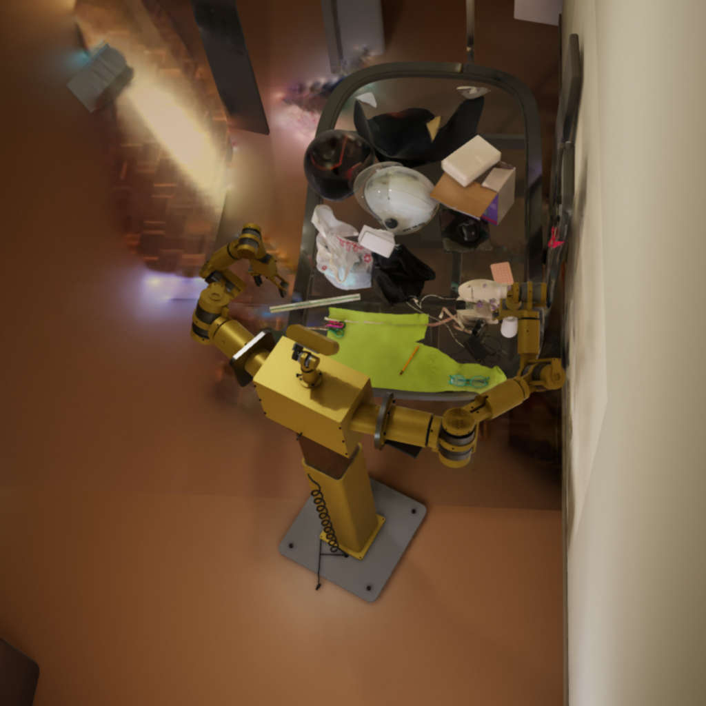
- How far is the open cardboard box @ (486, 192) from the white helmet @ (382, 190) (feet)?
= 1.2
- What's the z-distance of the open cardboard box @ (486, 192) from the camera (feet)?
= 12.9
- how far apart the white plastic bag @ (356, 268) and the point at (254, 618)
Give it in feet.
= 4.6
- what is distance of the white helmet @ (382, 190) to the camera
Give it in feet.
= 13.0
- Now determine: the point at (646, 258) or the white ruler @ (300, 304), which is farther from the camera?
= white ruler @ (300, 304)
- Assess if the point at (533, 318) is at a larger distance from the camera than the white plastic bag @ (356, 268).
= no
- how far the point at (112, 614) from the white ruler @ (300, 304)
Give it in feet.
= 4.7
